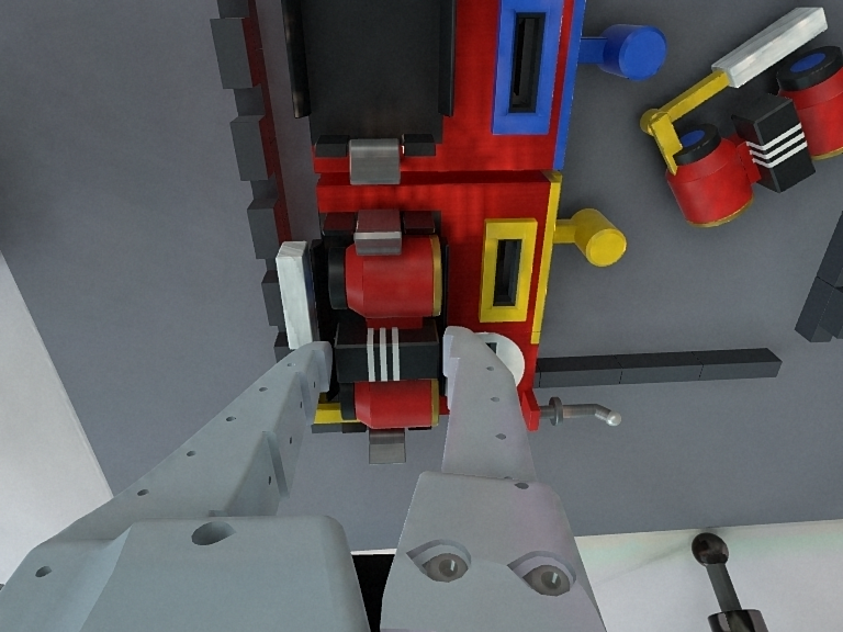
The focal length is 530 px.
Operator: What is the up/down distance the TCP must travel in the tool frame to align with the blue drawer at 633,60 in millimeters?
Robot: up 62
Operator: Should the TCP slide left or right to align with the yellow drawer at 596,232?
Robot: right
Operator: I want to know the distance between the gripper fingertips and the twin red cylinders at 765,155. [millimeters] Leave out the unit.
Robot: 117
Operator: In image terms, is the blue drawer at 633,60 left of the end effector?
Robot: nope
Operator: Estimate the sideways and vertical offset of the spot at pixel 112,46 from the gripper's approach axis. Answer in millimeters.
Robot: left 80 and up 65
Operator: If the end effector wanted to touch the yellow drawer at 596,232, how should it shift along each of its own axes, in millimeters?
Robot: right 57, up 17 and forward 37
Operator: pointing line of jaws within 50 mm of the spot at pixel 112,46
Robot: nope
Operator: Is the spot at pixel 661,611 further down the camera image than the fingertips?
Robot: yep
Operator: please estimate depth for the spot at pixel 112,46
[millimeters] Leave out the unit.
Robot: 146
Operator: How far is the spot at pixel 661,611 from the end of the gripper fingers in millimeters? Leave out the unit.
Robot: 285
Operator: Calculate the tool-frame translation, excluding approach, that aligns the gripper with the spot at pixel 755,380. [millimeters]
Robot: right 146 and down 61
